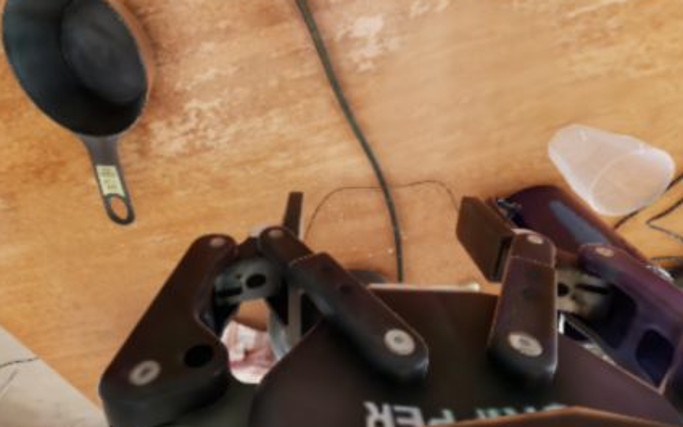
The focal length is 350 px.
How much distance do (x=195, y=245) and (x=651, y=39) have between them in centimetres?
32.2

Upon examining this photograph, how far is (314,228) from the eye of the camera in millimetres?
323

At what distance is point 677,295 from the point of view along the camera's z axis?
101 mm

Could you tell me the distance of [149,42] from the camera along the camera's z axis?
21.4 cm

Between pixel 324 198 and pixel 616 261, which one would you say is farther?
pixel 324 198

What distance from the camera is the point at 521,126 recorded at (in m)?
0.28

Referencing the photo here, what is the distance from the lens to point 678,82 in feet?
0.87

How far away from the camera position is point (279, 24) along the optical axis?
219 mm

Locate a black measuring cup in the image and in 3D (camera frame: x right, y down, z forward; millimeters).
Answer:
[70,45], at (-186, -115, 213)

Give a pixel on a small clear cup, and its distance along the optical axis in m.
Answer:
(619,168), 0.268 m

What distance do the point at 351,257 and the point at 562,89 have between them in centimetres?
22.2

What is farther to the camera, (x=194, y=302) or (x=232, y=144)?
(x=232, y=144)

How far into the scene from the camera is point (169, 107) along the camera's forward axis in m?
0.24

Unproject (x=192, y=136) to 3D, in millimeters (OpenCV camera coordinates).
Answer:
(-119, -62, 260)

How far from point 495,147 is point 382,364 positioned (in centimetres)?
25.9

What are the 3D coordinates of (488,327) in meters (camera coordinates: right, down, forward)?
(0.034, 0.026, 0.088)

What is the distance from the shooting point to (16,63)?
0.615ft

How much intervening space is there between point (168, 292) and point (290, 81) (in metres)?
0.19

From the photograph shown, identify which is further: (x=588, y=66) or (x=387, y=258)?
(x=387, y=258)
